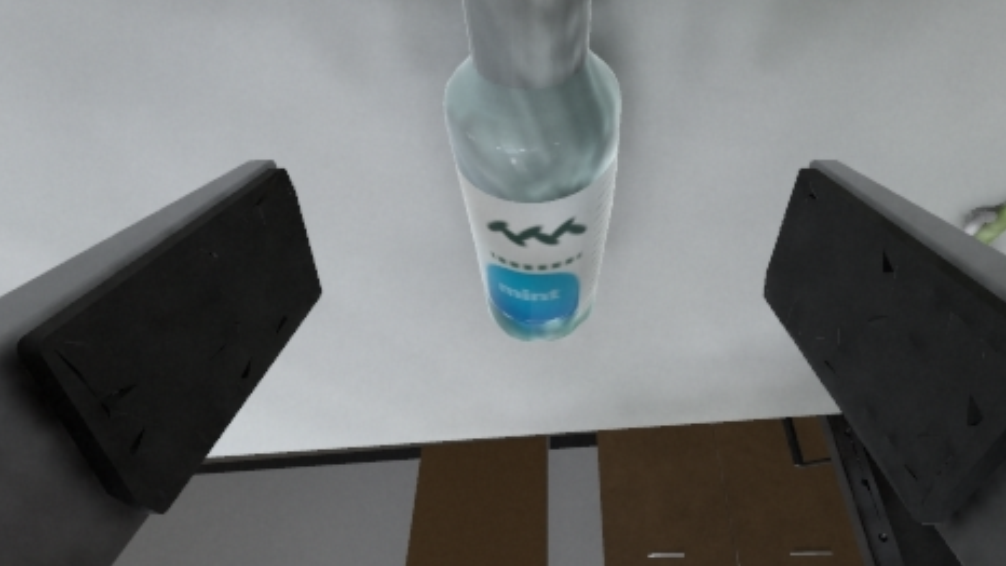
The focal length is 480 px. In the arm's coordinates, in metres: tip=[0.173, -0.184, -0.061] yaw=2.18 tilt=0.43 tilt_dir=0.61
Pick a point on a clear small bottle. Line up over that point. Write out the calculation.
Clear small bottle: pixel (542, 169)
Going straight down, the gripper lands at: (541, 121)
Error right in the picture ≈ 0.000 m
Error up in the picture ≈ -0.009 m
Picture right, in the arm's axes = (cos(yaw), sin(yaw)) = (cos(2.18), sin(2.18)) = (-0.572, 0.820)
Picture up, in the arm's axes = (-sin(yaw), cos(yaw)) = (-0.820, -0.572)
Move = error right · picture right + error up · picture up = 0.000 · (-0.572, 0.820) + (-0.009) · (-0.820, -0.572) = (0.007, 0.005) m
Goal = tip + move = (0.173, -0.184) + (0.007, 0.005) = (0.180, -0.179) m
Distance to move = √(0.007² + 0.005²) = 0.009 m
Already lined up (within 0.02 m)? 0.009 < 0.02, so yes
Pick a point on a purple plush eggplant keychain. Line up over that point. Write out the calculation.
Purple plush eggplant keychain: pixel (981, 227)
Going straight down, the gripper lands at: (541, 121)
Error right in the picture ≈ 0.155 m
Error up in the picture ≈ -0.070 m
Picture right, in the arm's axes = (cos(yaw), sin(yaw)) = (cos(2.18), sin(2.18)) = (-0.572, 0.820)
Picture up, in the arm's axes = (-sin(yaw), cos(yaw)) = (-0.820, -0.572)
Move = error right · picture right + error up · picture up = 0.155 · (-0.572, 0.820) + (-0.070) · (-0.820, -0.572) = (-0.031, 0.167) m
Goal = tip + move = (0.173, -0.184) + (-0.031, 0.167) = (0.142, -0.017) m
Distance to move = √((-0.031)² + 0.167²) = 0.170 m
Already lined up (within 0.02 m)? 0.170 ≥ 0.02, so no
